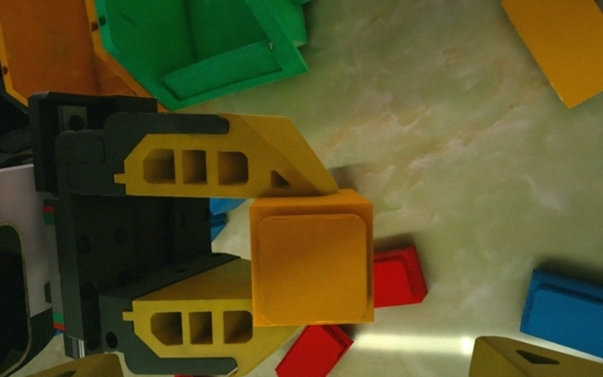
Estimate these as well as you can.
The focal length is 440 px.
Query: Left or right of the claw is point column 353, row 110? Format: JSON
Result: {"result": "right"}
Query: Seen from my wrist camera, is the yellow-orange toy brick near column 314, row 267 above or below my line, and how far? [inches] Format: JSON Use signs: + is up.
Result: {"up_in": 0.5}
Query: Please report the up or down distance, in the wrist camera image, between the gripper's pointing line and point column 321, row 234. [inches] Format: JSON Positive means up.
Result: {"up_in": 0.8}
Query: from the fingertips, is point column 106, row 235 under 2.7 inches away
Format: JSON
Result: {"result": false}
